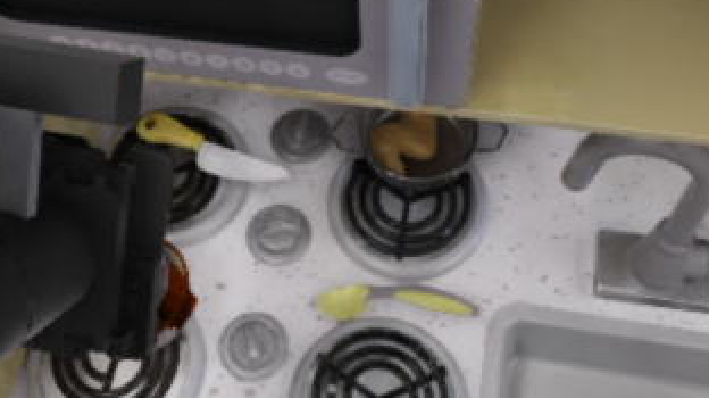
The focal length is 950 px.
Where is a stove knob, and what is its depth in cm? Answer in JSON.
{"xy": [260, 353], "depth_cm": 71.3}
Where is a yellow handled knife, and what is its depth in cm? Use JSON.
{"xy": [239, 162], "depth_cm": 79.3}
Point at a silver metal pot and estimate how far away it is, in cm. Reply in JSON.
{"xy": [451, 130], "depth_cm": 80.4}
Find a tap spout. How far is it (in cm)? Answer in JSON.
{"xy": [678, 224], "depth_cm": 65.7}
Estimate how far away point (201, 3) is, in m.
0.524
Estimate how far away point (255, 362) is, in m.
0.710
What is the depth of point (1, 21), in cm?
56.1
